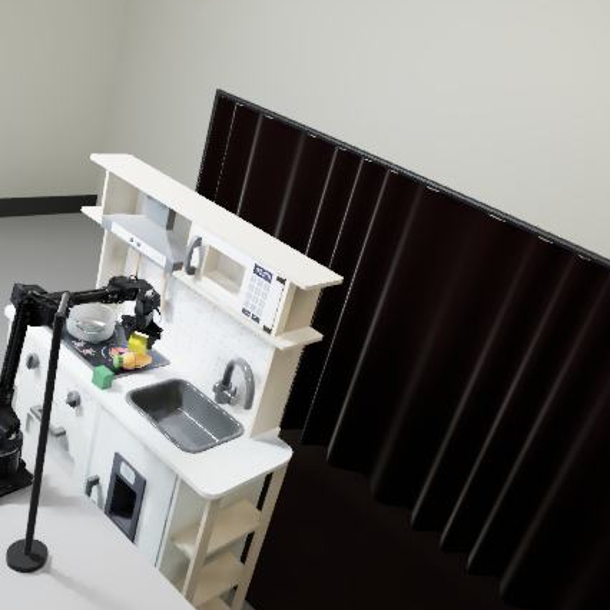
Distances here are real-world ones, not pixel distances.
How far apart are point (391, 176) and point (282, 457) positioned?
1.001 metres

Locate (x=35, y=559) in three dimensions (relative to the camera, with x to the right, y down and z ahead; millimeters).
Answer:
(-471, 444, 1228)

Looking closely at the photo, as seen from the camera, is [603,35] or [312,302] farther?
[603,35]

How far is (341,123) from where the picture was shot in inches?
113.04

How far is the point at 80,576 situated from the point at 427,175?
6.272 feet

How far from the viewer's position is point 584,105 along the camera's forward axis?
7.439 feet

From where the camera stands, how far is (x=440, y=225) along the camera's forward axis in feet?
6.881

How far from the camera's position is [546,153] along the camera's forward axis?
7.764ft

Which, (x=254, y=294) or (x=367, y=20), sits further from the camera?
(x=367, y=20)

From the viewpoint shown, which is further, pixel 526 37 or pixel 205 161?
pixel 205 161

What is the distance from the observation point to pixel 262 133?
2.418 m

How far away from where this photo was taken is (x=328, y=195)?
2.300 meters

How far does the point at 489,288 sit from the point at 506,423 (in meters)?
0.384

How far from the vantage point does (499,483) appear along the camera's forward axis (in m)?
2.121

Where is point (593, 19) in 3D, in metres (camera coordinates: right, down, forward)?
(0.883, -0.874, 2.216)

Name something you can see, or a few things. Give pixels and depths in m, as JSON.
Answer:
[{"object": "microwave", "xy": [259, 284], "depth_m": 1.417}, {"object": "tap spout", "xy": [251, 380], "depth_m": 1.520}]

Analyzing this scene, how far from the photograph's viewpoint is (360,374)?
232.5 centimetres

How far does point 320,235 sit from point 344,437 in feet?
2.246
